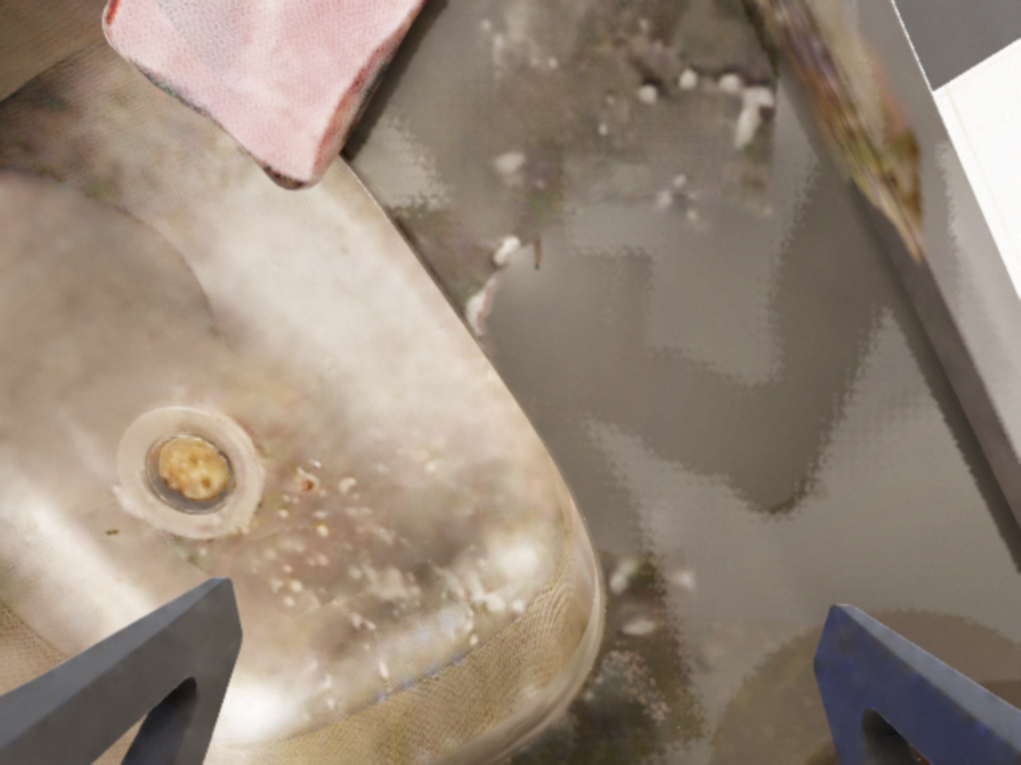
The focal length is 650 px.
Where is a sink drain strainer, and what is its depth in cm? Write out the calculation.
Pixel: (200, 461)
Endpoints: (160, 441), (221, 502)
Apparent span = sqrt((221 - 160)^2 + (502 - 441)^2) = 86 px
Physical span ≈ 4.8 cm
Distance from the camera = focal length * physical span / apparent span = 650 * 4.8 / 86 = 36.3 cm
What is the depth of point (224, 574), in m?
0.386
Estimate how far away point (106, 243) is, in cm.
32.5
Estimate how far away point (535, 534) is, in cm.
35.5
